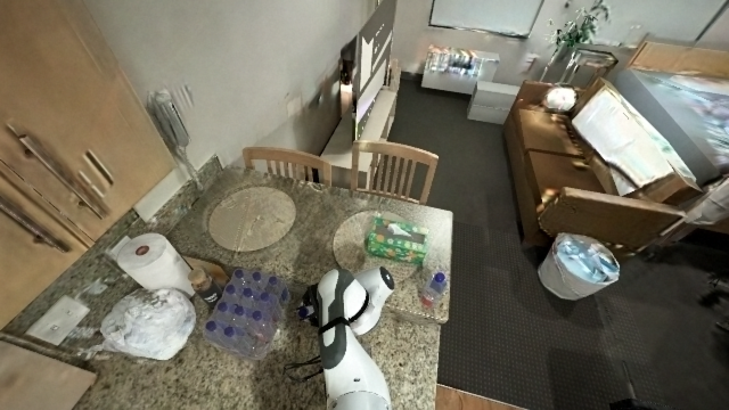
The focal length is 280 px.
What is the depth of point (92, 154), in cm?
57.9
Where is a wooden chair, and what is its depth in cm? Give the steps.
Pixel: (359, 146)
Edge pixels: (352, 162), (432, 179)
Apparent size = sqrt((432 - 352)^2 + (179 - 162)^2) = 82 px
Actual size: about 46.2 cm
Depth = focal length * actual size / apparent size = 280 * 46.2 / 82 = 157.8 cm
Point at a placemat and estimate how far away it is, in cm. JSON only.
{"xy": [265, 210], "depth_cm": 130.2}
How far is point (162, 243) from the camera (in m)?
0.974
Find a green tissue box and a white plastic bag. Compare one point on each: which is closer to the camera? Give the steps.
Green tissue box: at (394, 249), depth: about 111.5 cm
White plastic bag: at (141, 333), depth: about 87.2 cm
Depths: 87.2 < 111.5
Answer: white plastic bag
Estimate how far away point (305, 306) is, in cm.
91.0
